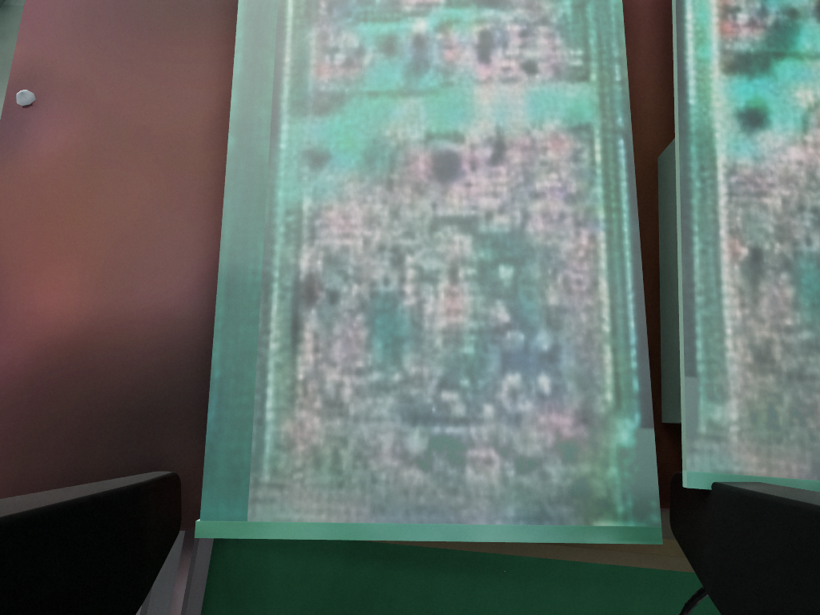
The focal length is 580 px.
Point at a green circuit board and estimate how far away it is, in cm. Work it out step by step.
Position in the image: (460, 284)
Edges: (218, 266), (642, 272)
Size in pixels = sqrt((642 - 218)^2 + (272 - 266)^2) = 424 px
Physical size ≈ 7.0 cm
Depth = focal length * physical size / size in pixels = 580 * 7.0 / 424 = 9.6 cm
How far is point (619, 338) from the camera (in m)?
0.092
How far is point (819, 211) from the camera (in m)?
0.095
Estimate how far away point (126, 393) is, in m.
0.114
